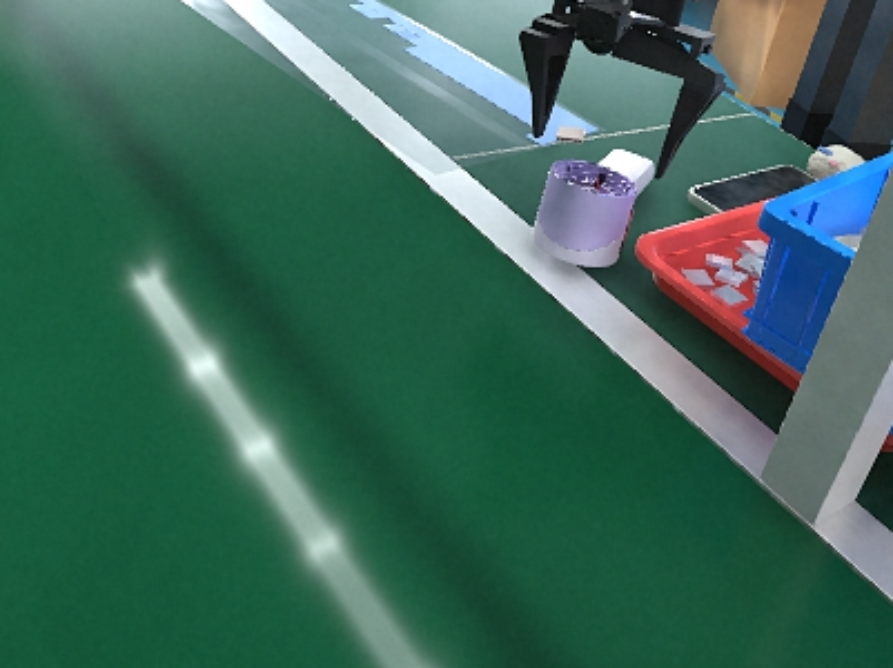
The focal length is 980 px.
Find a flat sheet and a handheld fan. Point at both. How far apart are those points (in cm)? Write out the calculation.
Flat sheet: at (475, 107), depth ≈ 90.5 cm
Handheld fan: at (580, 230), depth ≈ 68.0 cm
Difference in the image plane ≈ 14.9 cm
Depth difference = 90.5 - 68.0 = 22.5 cm
Distance = √(difference in the image plane² + depth difference²) = √(14.9² + 22.5²) = 27.0 cm
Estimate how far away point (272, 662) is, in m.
0.40
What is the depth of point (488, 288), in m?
0.66
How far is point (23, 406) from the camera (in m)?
0.48
